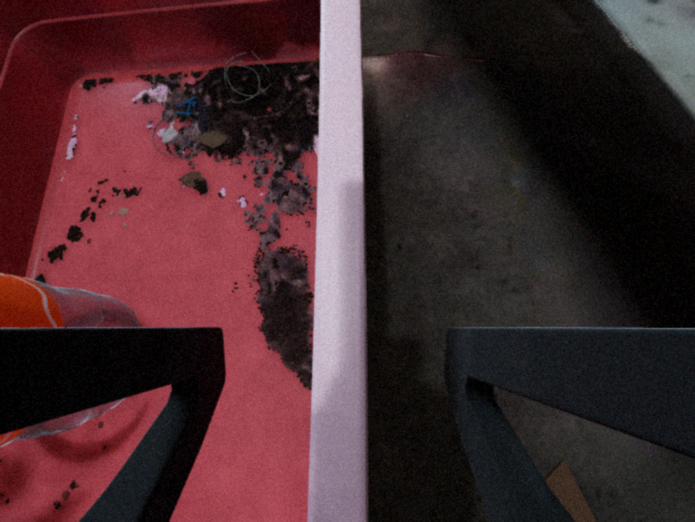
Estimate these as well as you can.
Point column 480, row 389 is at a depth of 6.9 cm.
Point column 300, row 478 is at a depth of 25.3 cm.
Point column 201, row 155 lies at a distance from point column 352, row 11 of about 28.5 cm.
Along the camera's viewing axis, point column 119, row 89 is 36.2 cm out.
